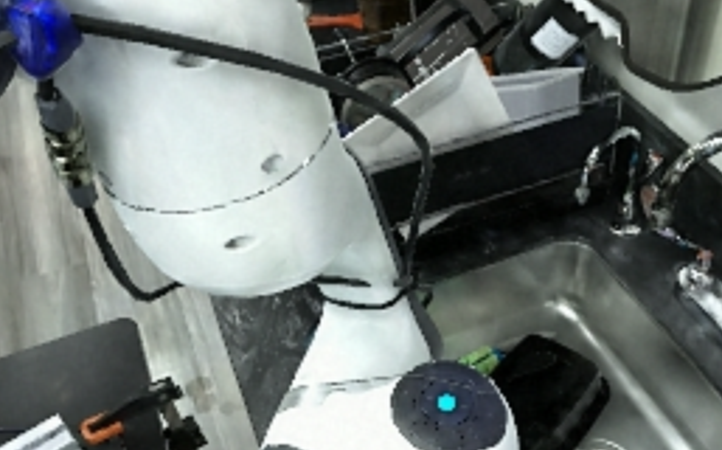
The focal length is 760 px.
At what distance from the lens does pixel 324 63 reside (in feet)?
3.621

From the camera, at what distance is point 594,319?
1.034 meters

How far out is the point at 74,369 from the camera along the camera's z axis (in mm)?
929

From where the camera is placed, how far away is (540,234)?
99.8cm

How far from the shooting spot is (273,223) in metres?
0.337

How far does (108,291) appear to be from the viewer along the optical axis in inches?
91.35

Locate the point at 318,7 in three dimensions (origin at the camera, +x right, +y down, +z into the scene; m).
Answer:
(-0.072, -0.413, 1.572)

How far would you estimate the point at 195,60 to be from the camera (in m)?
0.295

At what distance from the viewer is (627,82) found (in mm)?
1038
